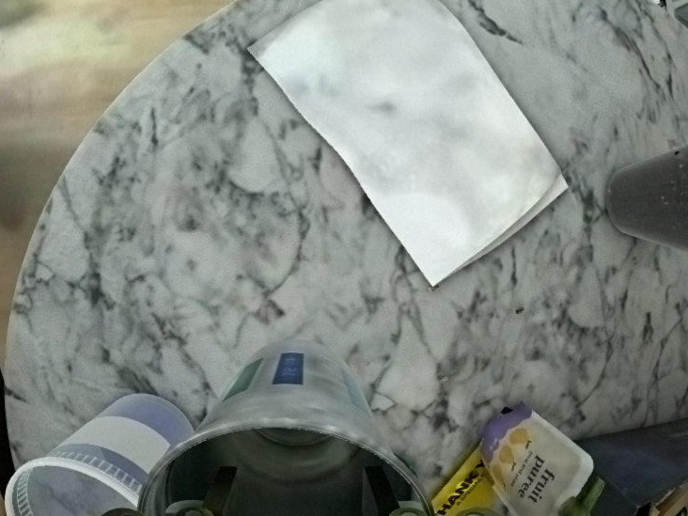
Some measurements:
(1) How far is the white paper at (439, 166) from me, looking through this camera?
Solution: 12.8 inches
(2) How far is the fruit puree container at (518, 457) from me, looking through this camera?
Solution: 11.9 inches
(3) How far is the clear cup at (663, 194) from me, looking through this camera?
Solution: 10.2 inches
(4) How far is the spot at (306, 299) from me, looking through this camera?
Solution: 13.0 inches
